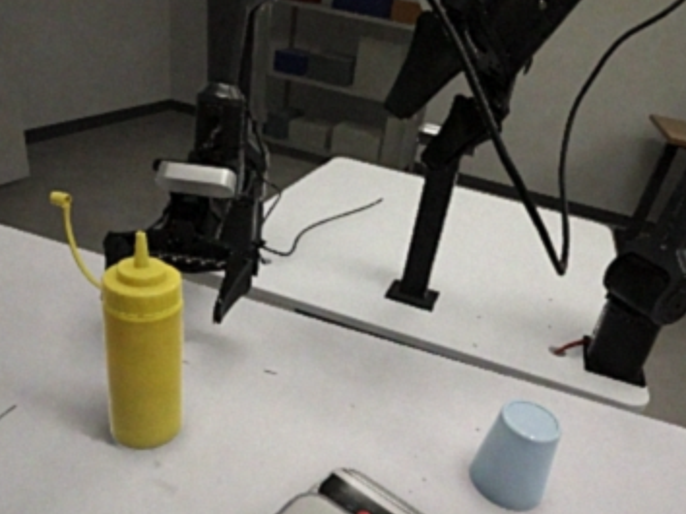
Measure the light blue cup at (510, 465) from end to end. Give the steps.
Real size: about 10.0 cm
Edge pixels: (499, 506), (529, 401)
Size in the image = sqrt((529 - 499)^2 + (506 - 401)^2) = 109 px
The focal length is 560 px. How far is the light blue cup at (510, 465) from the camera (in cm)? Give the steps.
Distance from the camera = focal length * real size / size in the image = 560 * 10.0 / 109 = 51.4 cm
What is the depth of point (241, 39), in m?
0.64
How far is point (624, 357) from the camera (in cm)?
73.0
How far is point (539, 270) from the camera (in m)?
1.02
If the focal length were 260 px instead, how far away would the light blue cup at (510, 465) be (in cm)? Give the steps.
Distance from the camera = focal length * real size / size in the image = 260 * 10.0 / 109 = 23.9 cm
